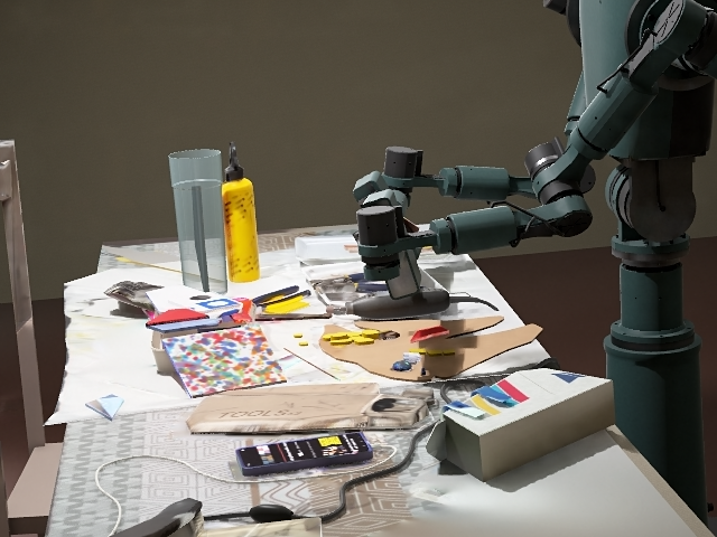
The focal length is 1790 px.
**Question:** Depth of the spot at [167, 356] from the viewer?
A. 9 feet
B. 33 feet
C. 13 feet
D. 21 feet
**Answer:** A.

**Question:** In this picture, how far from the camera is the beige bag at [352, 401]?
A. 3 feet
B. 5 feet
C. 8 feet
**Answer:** C.

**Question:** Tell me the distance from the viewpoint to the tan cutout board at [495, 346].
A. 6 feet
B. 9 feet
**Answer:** B.

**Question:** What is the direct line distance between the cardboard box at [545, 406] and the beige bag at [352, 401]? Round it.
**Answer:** 1 foot

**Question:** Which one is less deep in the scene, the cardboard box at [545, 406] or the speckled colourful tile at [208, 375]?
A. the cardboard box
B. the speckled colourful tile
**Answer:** A.

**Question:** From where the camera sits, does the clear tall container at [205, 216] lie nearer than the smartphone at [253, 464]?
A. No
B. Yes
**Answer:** A.

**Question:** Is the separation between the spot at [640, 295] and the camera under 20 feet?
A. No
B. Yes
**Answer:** B.

